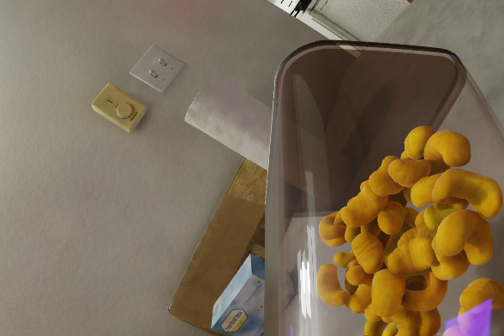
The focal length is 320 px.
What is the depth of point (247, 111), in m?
0.49
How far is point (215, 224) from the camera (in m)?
0.68
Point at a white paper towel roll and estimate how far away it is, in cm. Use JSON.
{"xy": [206, 112], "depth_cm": 47.7}
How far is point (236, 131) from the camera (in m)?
0.48
